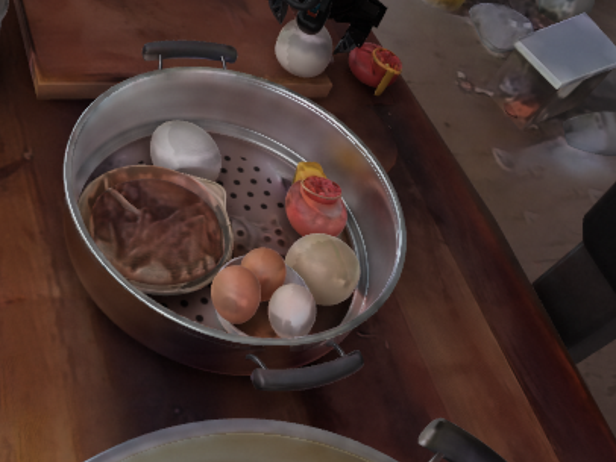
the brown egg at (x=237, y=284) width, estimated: 4.6 centimetres
